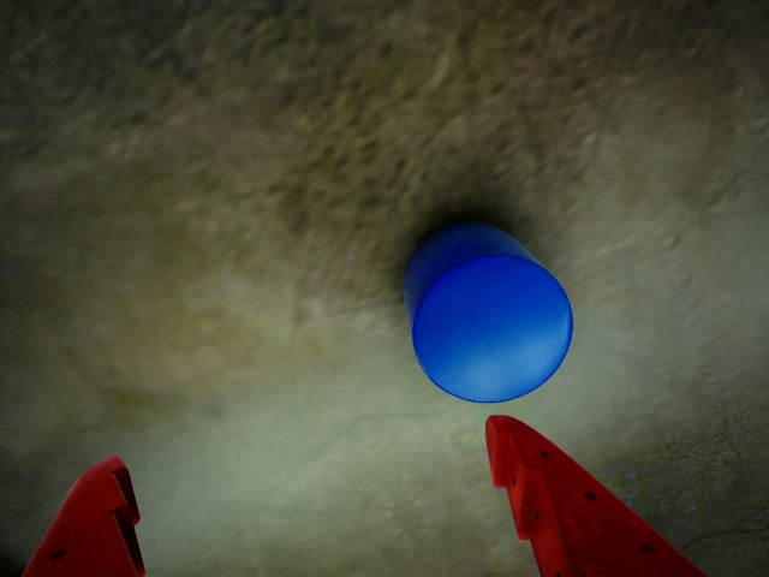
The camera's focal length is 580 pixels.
Input: How far off is the blue cylinder from the hand's fingertips?
Output: Approximately 3.8 centimeters
Input: How far off is the surface at (144,355) from the hand's fingertips?
Output: Approximately 9.4 centimeters
Input: How far off is the surface at (126,448) from the hand's fingertips?
Output: Approximately 11.0 centimeters
Input: How far off is the surface at (603,268) from the hand's fingertips?
Output: Approximately 8.9 centimeters
